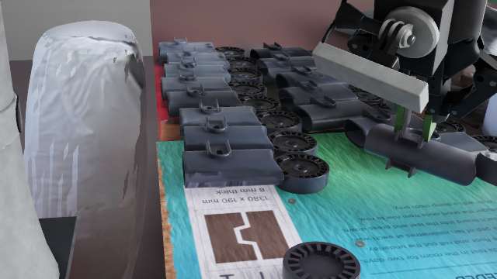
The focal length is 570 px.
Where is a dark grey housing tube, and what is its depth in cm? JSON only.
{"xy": [212, 173], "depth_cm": 59.4}
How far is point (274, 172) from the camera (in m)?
0.60
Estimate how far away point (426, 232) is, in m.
0.56
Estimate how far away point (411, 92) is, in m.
0.36
